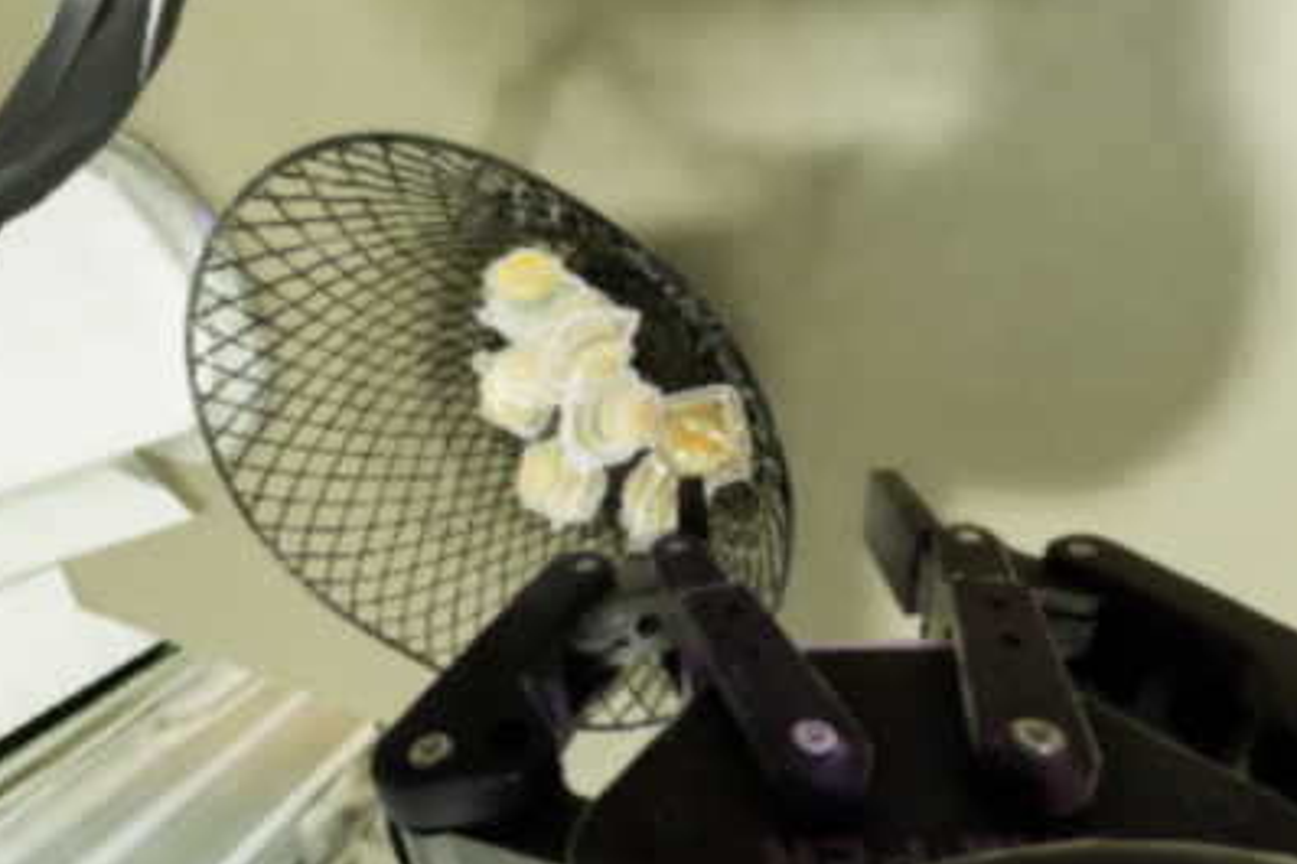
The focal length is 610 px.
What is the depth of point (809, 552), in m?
0.274
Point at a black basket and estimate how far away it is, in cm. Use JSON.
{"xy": [790, 533], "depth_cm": 15.4}
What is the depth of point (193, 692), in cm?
58.5
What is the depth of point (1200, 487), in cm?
21.4
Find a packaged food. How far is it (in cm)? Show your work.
Position in the image: (588, 441)
Edges: (560, 425), (651, 414)
Apparent size = sqrt((651 - 560)^2 + (425 - 414)^2) = 92 px
Actual size: about 3.6 cm
Distance from the camera = focal length * actual size / apparent size = 610 * 3.6 / 92 = 23.9 cm
